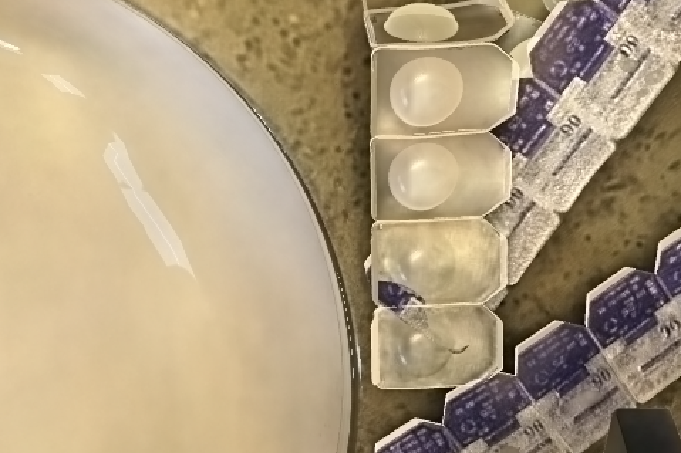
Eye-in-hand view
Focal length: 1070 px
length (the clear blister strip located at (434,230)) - 0.126 m
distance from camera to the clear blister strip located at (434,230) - 0.354 m
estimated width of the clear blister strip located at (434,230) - 0.045 m
